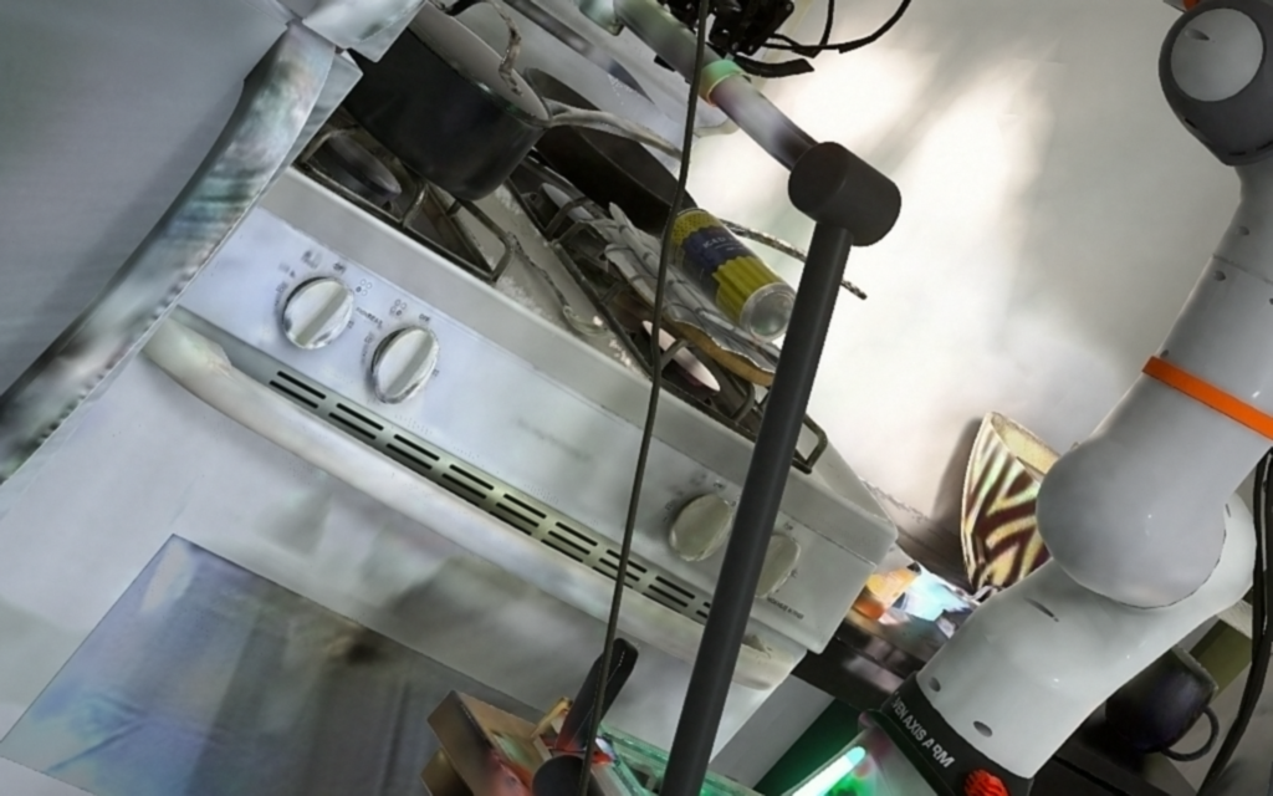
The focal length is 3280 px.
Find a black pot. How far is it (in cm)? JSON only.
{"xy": [469, 153], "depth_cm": 247.0}
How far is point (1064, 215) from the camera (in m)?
3.783
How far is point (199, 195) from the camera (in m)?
2.157
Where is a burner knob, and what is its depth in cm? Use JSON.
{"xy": [316, 311], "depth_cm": 238.1}
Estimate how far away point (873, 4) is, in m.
3.485
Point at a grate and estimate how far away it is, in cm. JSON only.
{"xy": [389, 218], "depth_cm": 246.5}
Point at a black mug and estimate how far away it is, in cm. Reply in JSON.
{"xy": [1189, 685], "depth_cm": 367.8}
